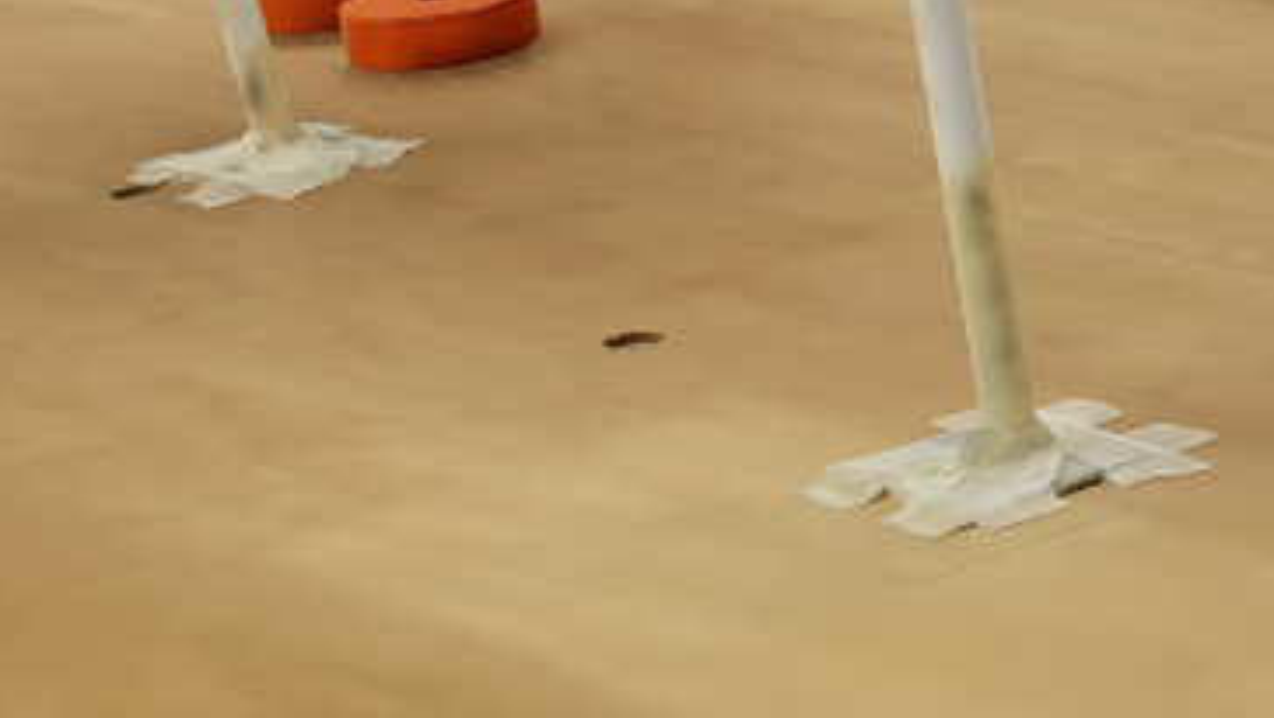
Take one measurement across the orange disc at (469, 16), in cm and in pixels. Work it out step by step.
True span ~ 3.6 cm
Endpoints: (343, 37), (538, 5)
Span in the image = sqrt((538 - 343)**2 + (37 - 5)**2) = 198 px
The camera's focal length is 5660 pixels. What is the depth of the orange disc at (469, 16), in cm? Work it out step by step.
Distance from the camera = focal length * true span / span in the image = 5660 * 3.6 / 198 = 102.9 cm
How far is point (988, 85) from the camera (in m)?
0.96
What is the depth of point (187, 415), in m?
0.83
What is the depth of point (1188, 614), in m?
0.69
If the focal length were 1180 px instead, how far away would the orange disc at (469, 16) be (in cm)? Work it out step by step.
Distance from the camera = focal length * true span / span in the image = 1180 * 3.6 / 198 = 21.5 cm
